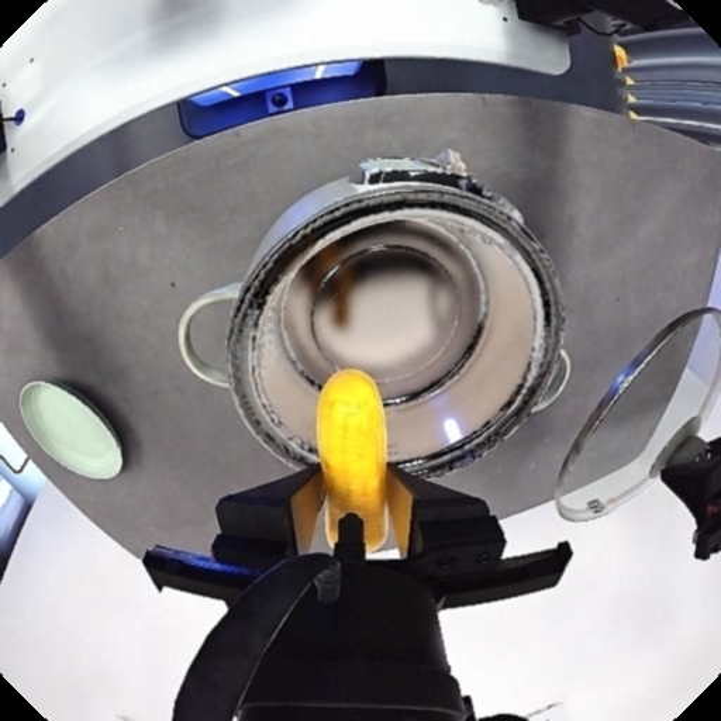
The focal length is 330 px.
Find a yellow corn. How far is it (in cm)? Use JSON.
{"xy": [364, 425], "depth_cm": 13.0}
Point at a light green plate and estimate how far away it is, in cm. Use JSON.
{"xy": [99, 455], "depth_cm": 39.4}
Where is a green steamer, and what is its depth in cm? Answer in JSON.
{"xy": [347, 266], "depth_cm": 25.1}
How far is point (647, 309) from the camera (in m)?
0.373
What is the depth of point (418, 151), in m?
0.247
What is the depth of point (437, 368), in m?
0.320
